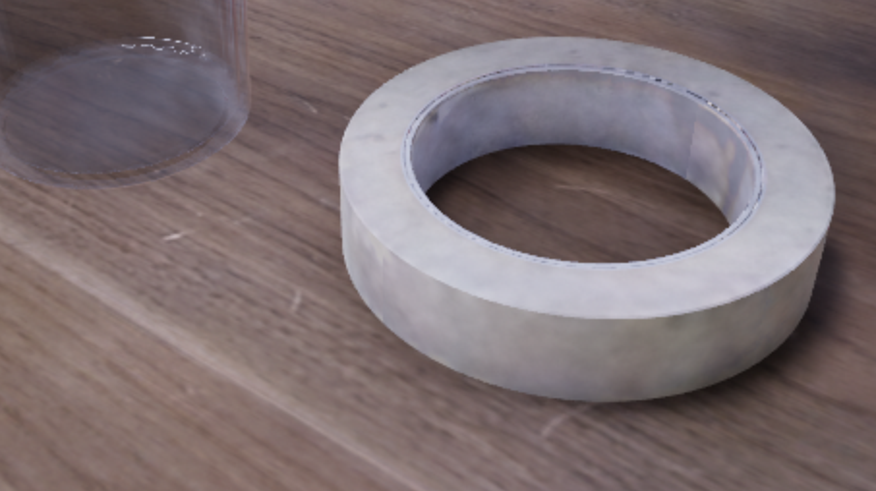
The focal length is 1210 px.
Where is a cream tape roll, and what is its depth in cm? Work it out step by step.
Position in the image: (517, 306)
Opposite edges: (340, 188), (823, 249)
Apparent size = √((823 − 340)² + (249 − 188)²) = 487 px
Real size ≈ 10.5 cm
Depth = focal length × real size / apparent size = 1210 × 10.5 / 487 = 26.1 cm
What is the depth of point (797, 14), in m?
0.39
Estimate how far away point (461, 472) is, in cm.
24.2
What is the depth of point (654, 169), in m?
0.32
